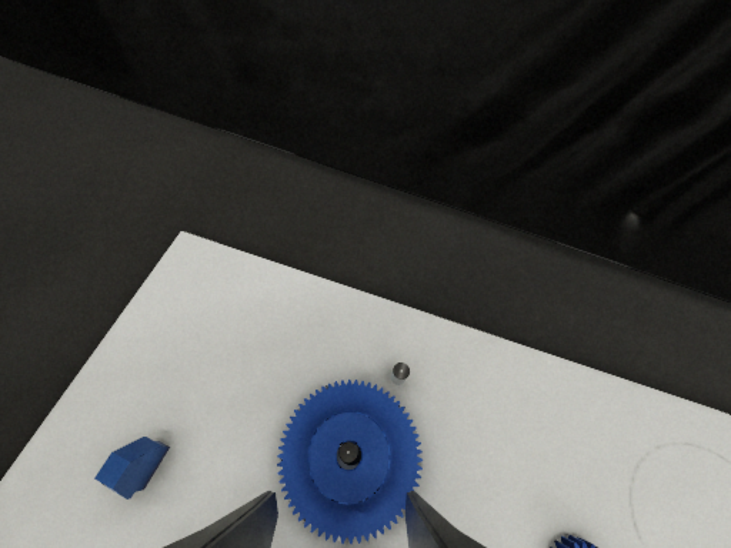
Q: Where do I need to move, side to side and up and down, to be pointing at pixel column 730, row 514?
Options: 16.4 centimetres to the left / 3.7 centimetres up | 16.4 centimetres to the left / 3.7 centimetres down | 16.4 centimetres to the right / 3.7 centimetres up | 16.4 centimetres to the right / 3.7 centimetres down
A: 16.4 centimetres to the right / 3.7 centimetres down
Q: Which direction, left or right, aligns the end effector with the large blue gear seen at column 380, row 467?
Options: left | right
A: right
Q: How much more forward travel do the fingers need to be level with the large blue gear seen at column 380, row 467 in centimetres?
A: 2.1 centimetres
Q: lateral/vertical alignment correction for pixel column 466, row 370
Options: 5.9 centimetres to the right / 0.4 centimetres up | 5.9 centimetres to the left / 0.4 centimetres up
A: 5.9 centimetres to the right / 0.4 centimetres up
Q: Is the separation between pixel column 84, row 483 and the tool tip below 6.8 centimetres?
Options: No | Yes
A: No
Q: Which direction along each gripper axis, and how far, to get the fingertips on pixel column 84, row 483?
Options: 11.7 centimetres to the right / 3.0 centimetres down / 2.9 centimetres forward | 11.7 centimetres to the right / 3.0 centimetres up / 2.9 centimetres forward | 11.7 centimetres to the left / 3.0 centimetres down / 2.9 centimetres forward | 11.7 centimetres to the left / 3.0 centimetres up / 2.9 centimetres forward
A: 11.7 centimetres to the left / 3.0 centimetres down / 2.9 centimetres forward
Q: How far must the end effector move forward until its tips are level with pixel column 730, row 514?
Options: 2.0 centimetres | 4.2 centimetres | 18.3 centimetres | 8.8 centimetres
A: 2.0 centimetres
